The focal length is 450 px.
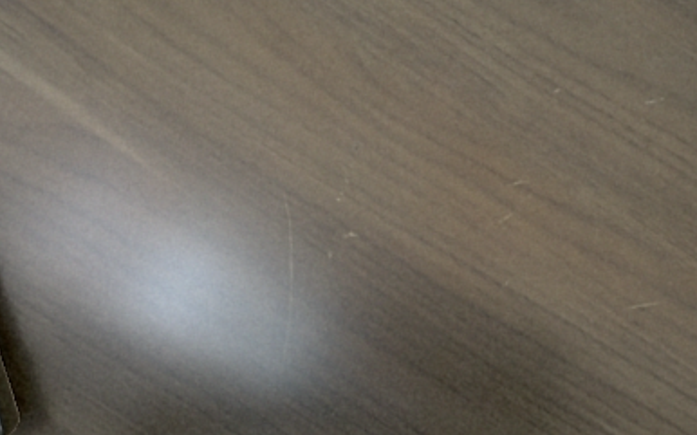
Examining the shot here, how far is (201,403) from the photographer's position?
0.17 m

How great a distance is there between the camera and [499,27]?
21.4cm

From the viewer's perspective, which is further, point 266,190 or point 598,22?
point 598,22

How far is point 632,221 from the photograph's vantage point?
21.3 cm

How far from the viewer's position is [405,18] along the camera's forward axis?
207 millimetres

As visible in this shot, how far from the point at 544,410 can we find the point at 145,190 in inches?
7.49

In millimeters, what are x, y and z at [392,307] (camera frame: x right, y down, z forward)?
(15, 39, 190)

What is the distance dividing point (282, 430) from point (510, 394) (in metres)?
0.10

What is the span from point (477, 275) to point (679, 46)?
0.14 metres

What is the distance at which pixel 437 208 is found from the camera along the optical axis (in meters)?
0.20

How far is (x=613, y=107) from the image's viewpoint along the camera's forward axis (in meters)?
0.22

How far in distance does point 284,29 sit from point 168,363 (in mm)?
150

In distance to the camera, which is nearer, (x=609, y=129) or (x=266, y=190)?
(x=266, y=190)

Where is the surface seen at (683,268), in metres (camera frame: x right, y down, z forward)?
(0.138, 0.024, 0.215)

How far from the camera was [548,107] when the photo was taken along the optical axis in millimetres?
213

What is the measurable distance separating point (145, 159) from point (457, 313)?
14.6 cm

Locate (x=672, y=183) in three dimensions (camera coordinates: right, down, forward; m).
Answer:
(0.134, -0.012, 0.219)

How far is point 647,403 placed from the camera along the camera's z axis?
0.671 ft

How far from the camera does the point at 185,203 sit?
180 mm

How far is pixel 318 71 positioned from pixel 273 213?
0.07m
